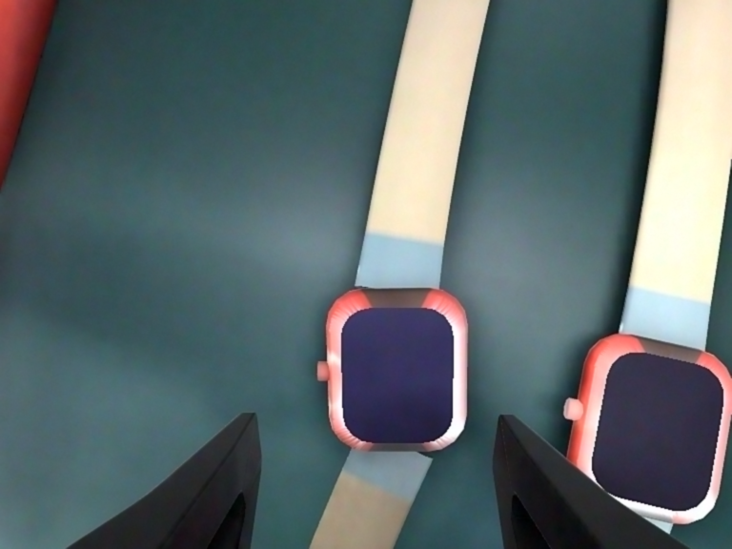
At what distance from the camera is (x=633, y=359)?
5.21 inches

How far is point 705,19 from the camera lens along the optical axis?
0.143m

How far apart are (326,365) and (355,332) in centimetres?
1.3

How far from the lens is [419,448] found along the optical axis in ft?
0.455

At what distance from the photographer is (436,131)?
146mm

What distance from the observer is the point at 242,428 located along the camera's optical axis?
0.097m

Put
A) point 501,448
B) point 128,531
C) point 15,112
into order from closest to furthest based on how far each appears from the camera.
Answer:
1. point 128,531
2. point 501,448
3. point 15,112

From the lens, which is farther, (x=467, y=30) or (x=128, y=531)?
(x=467, y=30)

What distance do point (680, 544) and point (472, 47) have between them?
0.416 ft

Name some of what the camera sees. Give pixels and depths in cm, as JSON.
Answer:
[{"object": "cream watch", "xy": [407, 374], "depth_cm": 13.5}]

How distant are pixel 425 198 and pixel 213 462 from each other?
0.283 feet

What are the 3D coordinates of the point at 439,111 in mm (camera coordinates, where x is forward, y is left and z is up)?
(147, -20, 44)

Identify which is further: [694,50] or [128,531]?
[694,50]

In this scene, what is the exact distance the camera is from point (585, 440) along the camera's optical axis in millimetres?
132

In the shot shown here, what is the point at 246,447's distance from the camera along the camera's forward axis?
0.098 metres

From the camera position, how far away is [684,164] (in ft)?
0.462

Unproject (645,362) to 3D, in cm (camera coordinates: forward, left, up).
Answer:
(13.2, -6.8, -2.1)

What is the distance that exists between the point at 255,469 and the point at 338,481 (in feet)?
0.146
